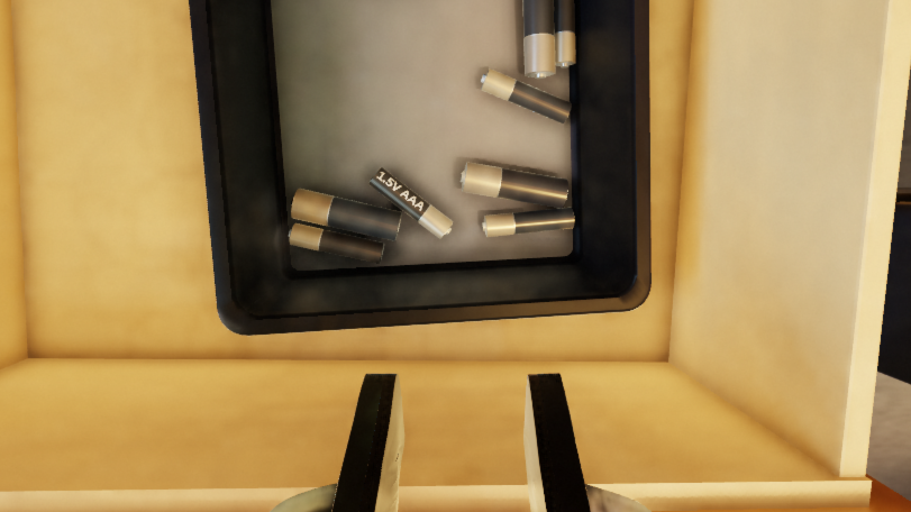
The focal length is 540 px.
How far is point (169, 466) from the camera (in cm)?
15.8
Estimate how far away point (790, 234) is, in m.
0.19
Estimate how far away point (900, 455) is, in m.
1.01
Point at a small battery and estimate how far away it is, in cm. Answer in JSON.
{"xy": [517, 96], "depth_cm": 24.6}
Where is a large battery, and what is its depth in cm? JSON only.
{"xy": [485, 184], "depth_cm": 24.5}
